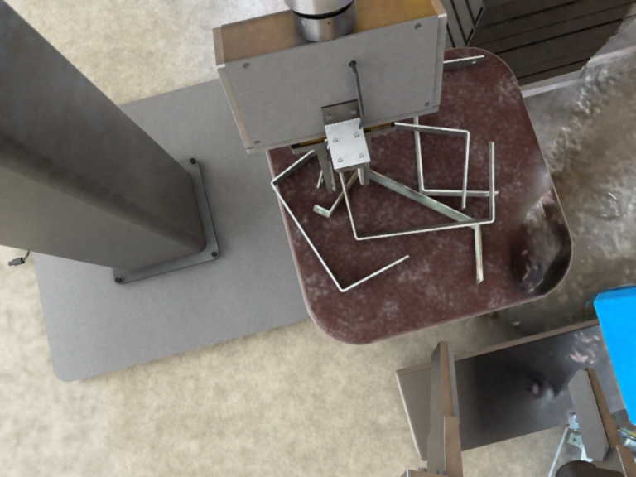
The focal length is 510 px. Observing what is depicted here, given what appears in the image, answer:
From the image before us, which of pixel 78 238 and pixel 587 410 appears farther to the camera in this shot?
pixel 78 238

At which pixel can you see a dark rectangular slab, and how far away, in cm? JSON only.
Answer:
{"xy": [527, 51], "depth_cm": 75.8}

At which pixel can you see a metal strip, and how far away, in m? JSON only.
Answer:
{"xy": [491, 166], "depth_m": 0.504}

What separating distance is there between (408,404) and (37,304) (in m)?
0.708

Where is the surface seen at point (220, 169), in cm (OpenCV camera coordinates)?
(-18.1, -12.9, 95.6)

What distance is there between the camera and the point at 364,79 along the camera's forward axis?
35.6 cm

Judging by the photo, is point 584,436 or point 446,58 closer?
point 584,436

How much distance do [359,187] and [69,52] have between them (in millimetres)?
802

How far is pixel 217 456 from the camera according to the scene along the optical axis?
0.916m

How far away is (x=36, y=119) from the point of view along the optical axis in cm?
42.1

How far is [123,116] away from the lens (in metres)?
0.648

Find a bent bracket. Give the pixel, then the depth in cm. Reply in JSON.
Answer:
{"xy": [391, 185], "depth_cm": 55.0}

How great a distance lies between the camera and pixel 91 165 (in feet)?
1.667

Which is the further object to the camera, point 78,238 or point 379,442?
point 379,442

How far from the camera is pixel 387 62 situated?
34.7cm

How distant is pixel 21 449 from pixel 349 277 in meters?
0.773

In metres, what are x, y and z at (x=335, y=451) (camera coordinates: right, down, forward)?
(0.031, 0.377, 0.908)

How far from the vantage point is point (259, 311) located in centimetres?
91.4

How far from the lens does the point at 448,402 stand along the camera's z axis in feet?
0.806

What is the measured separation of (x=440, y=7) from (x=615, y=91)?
822mm
